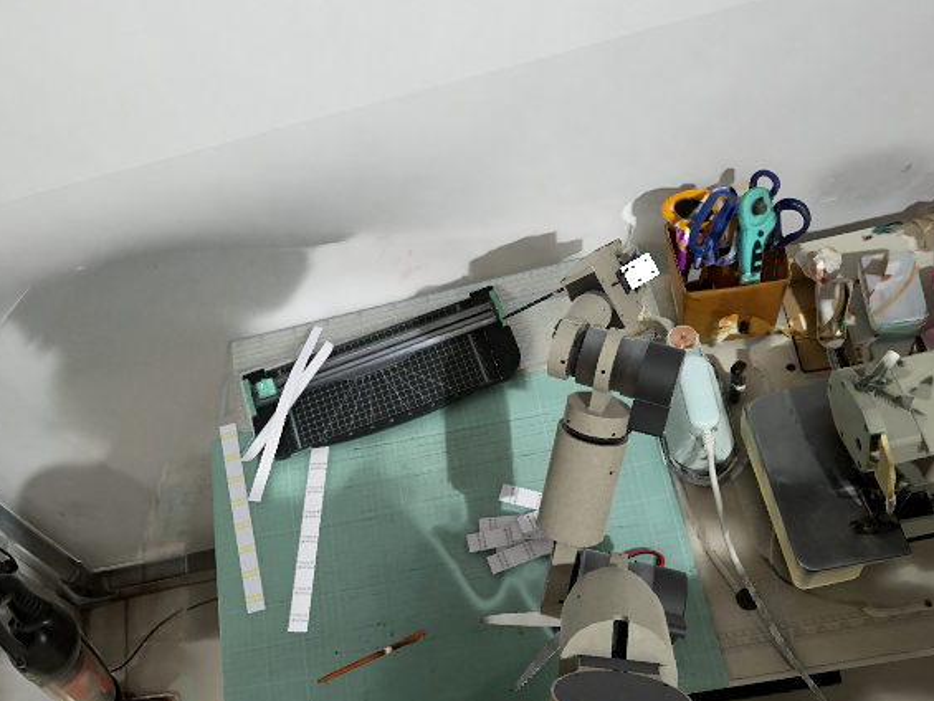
Can you tell how far the green cutting mat at (x=417, y=577) is from the camera? Report lengths in meters.
It's roughly 1.40 metres from the lens.
How far does the white printed paper strip at (x=298, y=599) lie from the point of view of this shot? Report lengths in meters.
That's 1.42 metres.
What's the biggest dimension of the black paper trimmer at (x=354, y=379)? Report lengths in meters.
Approximately 0.33 metres.
